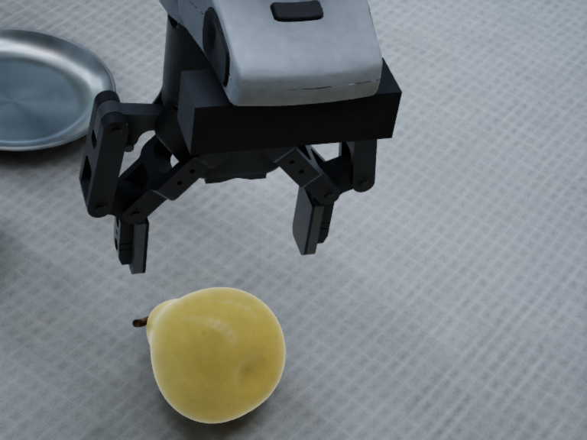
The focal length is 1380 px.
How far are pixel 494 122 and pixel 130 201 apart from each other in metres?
0.428

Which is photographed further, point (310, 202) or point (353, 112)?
point (310, 202)

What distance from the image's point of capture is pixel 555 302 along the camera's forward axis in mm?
895

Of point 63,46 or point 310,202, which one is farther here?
point 63,46

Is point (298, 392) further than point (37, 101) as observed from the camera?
No

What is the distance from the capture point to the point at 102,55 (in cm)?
102.4

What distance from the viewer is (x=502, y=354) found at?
0.852 meters

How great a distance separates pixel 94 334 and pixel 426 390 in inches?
7.82

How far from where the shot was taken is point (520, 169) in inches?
39.19

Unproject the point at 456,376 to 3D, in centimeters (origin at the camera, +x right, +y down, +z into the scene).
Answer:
(9.8, 9.4, 83.3)

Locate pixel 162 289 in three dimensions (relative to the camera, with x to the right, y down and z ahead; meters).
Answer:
(-0.081, 0.043, 0.851)

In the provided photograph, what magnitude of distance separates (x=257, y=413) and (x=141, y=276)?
126mm

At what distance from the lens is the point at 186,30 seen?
0.609m

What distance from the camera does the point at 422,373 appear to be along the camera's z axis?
83.0 centimetres

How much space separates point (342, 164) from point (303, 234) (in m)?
0.045

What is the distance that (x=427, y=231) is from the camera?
3.048 feet

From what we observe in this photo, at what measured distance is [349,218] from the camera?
0.927m
